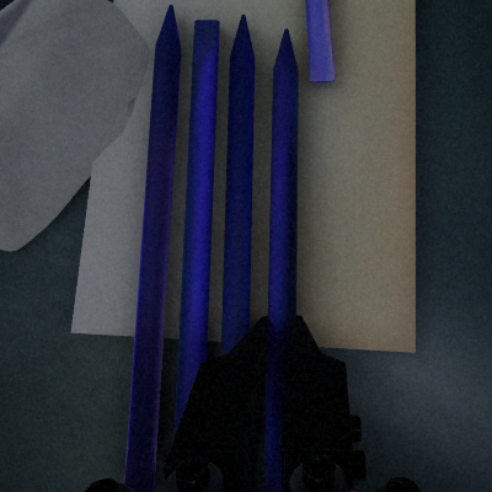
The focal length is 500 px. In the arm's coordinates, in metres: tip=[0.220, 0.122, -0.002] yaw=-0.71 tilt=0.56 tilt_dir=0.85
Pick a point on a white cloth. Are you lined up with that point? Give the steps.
White cloth: at (27, 80)
Where the gripper would land: (284, 320)
Error right in the picture ≈ -0.079 m
Error up in the picture ≈ 0.073 m
Picture right, in the arm's axes = (cos(yaw), sin(yaw)) = (cos(-0.71), sin(-0.71)) = (0.758, -0.652)
Picture up, in the arm's axes = (-sin(yaw), cos(yaw)) = (0.652, 0.758)
Move = error right × picture right + error up × picture up = -0.079 × (0.758, -0.652) + 0.073 × (0.652, 0.758) = (-0.012, 0.107) m
Goal = tip + move = (0.220, 0.122) + (-0.012, 0.107) = (0.208, 0.229) m
Length of the move = √((-0.012)² + 0.107²) = 0.108 m
Lined up (within 0.02 m)? 0.108 ≥ 0.02, so no
